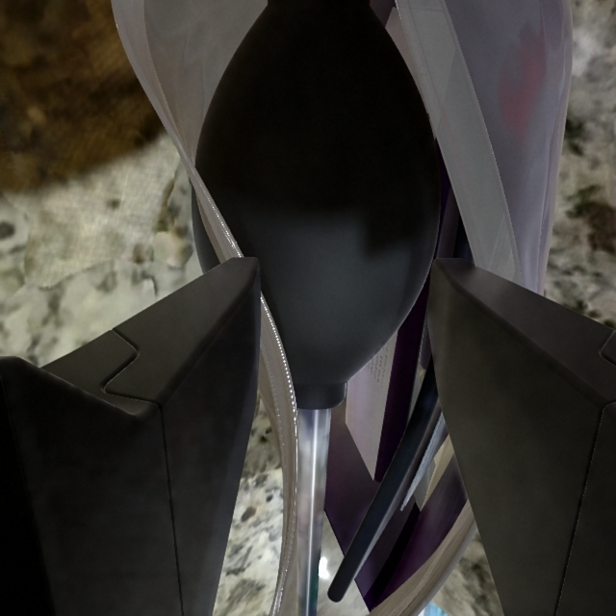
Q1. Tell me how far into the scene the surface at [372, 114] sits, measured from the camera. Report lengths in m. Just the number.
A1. 0.139

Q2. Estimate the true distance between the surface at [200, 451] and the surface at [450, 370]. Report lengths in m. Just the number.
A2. 0.037

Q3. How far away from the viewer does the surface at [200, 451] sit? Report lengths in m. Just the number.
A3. 0.071

